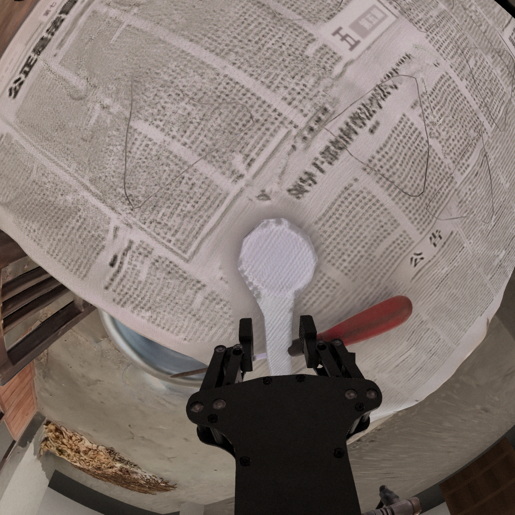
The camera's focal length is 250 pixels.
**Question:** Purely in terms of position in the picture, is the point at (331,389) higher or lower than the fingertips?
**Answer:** The point at (331,389) is lower in the picture.

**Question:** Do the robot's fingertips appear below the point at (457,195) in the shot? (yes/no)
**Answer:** Yes.

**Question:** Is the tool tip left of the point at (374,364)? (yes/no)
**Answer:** yes

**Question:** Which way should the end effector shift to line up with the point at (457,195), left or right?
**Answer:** Right, as far as I can tell.

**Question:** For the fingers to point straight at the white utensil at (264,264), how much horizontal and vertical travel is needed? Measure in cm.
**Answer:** The move is 0.8 cm to the left and 4.2 cm up.

